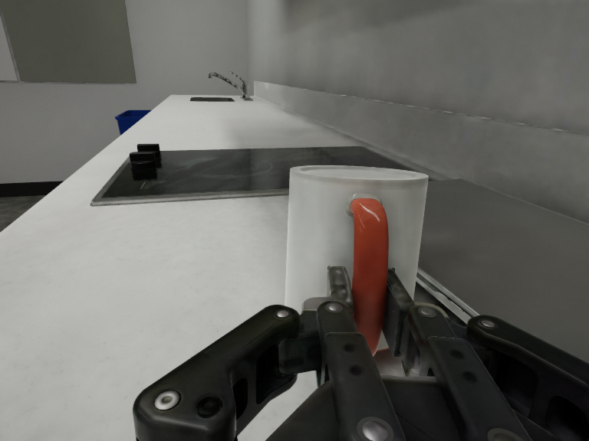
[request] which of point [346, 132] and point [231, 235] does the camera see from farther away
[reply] point [346, 132]
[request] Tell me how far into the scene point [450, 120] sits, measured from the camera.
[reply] Around 0.589 metres.
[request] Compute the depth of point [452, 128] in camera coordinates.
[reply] 0.585 metres, roughly.
